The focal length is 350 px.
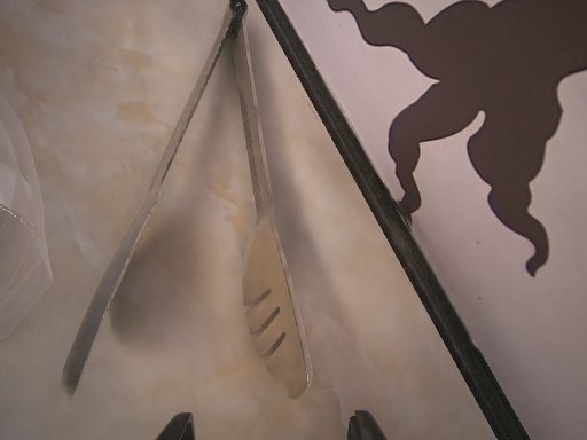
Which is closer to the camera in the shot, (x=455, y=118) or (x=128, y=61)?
(x=128, y=61)

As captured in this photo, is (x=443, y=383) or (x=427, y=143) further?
(x=427, y=143)

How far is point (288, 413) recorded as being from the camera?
17.7 centimetres

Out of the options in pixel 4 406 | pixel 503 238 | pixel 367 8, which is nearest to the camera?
pixel 4 406

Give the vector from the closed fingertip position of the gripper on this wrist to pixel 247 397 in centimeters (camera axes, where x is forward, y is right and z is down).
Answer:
(8.0, -1.7, 3.1)

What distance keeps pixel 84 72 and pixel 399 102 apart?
20.1cm

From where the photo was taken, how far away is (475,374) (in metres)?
0.26

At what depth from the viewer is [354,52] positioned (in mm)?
268

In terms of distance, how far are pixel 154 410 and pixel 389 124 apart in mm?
232

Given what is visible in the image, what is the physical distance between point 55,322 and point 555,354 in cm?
28.6

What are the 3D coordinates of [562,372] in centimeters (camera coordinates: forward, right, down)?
(22.9, 17.4, 9.9)

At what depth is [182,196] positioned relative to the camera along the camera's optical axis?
0.19 m

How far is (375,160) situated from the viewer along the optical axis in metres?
0.28

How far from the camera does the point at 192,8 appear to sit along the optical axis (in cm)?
24.0

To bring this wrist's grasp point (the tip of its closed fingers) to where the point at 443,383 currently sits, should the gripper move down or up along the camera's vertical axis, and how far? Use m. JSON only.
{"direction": "down", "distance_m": 0.046}

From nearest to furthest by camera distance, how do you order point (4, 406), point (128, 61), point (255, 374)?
point (4, 406) → point (255, 374) → point (128, 61)

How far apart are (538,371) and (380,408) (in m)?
0.12

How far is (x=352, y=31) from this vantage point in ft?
0.87

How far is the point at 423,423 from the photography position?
0.20 m

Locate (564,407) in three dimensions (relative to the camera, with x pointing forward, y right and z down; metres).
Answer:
(0.234, 0.179, 0.124)

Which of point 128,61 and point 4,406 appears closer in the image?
point 4,406

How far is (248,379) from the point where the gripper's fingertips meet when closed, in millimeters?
88

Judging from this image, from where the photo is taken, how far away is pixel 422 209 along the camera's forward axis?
0.26 m

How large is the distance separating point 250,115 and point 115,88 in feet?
0.25

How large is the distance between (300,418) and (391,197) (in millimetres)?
170

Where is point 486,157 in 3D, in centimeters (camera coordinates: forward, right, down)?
(22.4, 12.3, -4.0)

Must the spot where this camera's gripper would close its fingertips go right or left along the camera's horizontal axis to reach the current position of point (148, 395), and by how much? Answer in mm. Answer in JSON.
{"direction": "left", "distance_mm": 58}
